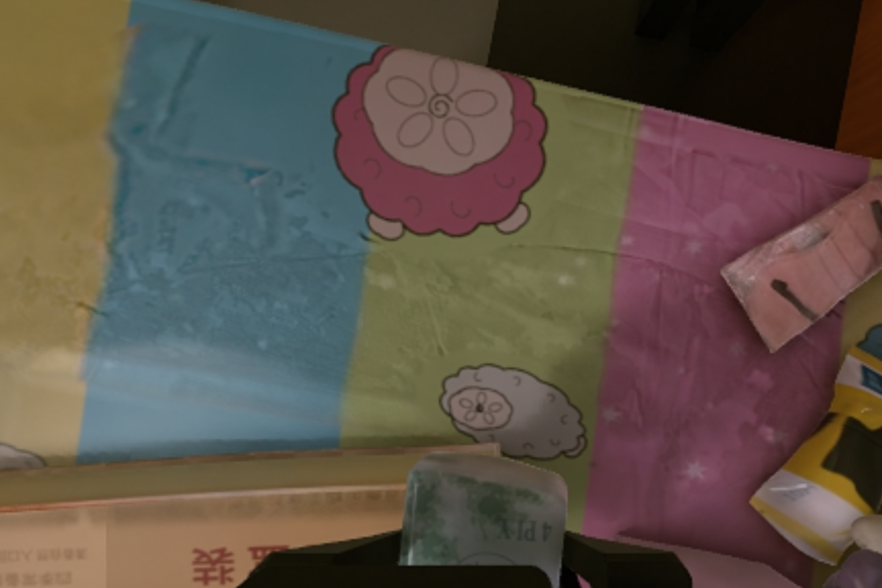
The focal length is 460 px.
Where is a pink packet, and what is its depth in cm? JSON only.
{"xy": [805, 264], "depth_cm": 23.4}
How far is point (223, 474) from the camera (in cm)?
22.1
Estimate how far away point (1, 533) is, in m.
0.231
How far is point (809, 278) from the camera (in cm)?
23.5
